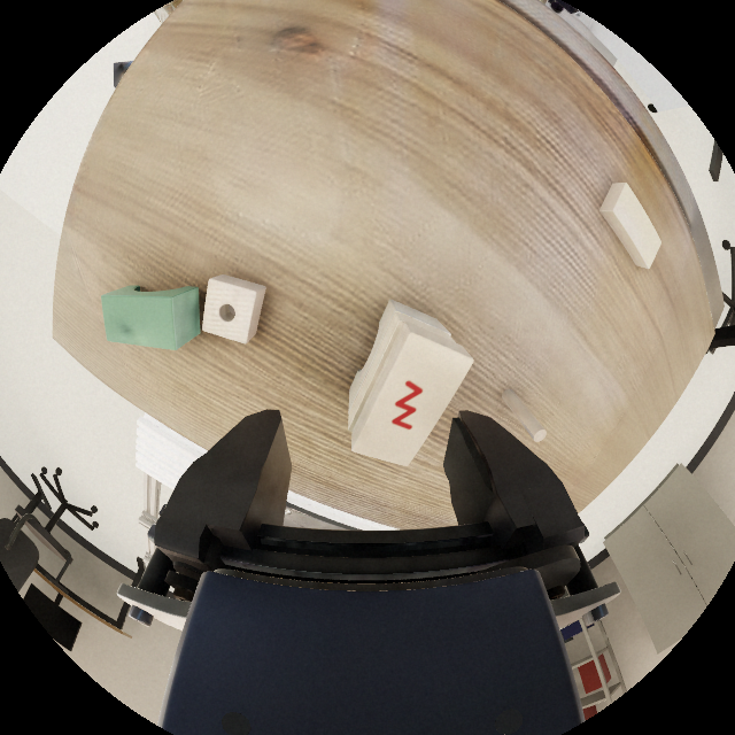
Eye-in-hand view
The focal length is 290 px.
(1) Calculate the distance from the wooden stick @ column 535, row 426 to the square wooden block @ column 238, row 318.
Solution: Roughly 17.6 centimeters.
(2) What is the depth value of the spot at column 433, row 229?
Solution: 13.9 centimeters or so.
(3) Estimate, in the real 3D scene, the distance from the spot at column 403, row 448 to the green arch block @ column 140, row 327.
Solution: roughly 15.6 centimeters
